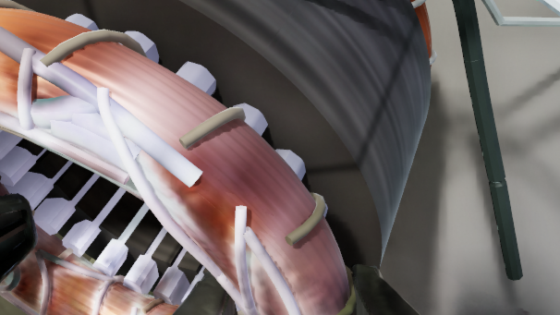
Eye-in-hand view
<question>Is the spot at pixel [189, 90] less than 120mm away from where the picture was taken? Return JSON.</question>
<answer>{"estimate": true}</answer>
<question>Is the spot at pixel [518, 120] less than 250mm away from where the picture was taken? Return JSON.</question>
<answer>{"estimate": true}</answer>
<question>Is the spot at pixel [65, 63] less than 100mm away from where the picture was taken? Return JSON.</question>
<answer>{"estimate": true}</answer>
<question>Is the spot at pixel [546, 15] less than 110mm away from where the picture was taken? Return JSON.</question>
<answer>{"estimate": false}</answer>
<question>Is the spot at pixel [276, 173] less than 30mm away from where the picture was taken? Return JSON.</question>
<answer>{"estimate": false}</answer>
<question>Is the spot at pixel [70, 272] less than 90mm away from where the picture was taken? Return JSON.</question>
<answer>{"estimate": false}</answer>
